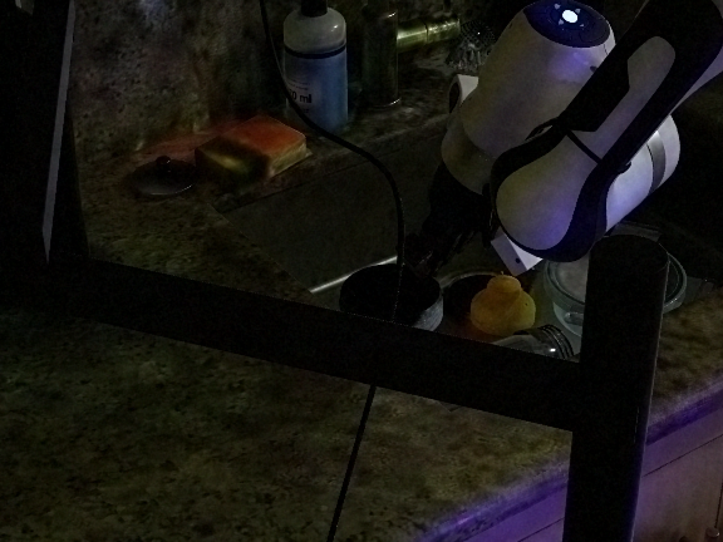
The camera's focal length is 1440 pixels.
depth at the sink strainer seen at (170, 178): 1.41m
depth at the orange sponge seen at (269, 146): 1.43m
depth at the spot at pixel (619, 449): 0.55m
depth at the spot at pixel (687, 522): 1.30m
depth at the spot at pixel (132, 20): 1.41m
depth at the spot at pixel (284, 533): 1.02m
